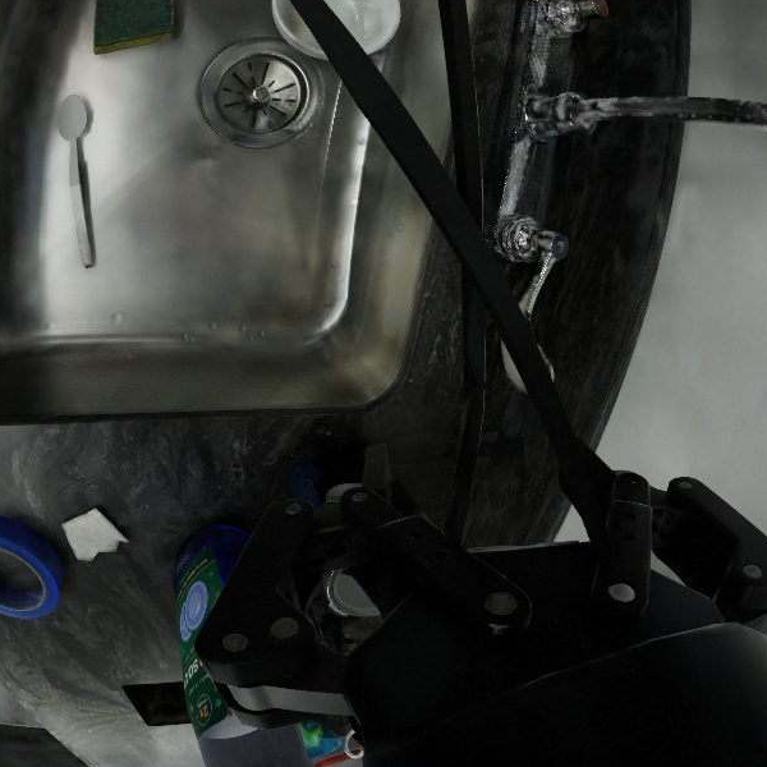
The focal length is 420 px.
1. Sideways distance, fingertips to the faucet handle at (587, 7)?
right: 4.2 in
2. Current distance from fingertips to the sink strainer?
about 15.8 in
3. What planar move lines the claw up with the white spoon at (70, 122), no forward motion?
left: 12.6 in; up: 9.5 in
4. If the hand keeps moving straight where it points, how far until the fingertips are level with the white spoon?
about 5.7 in
5. Which is closer, the sponge or the blue tape roll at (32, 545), to the gripper fingertips?
the blue tape roll
6. What is the remaining forward travel for the fingers to reach the faucet handle at (587, 7)?
about 4.2 in
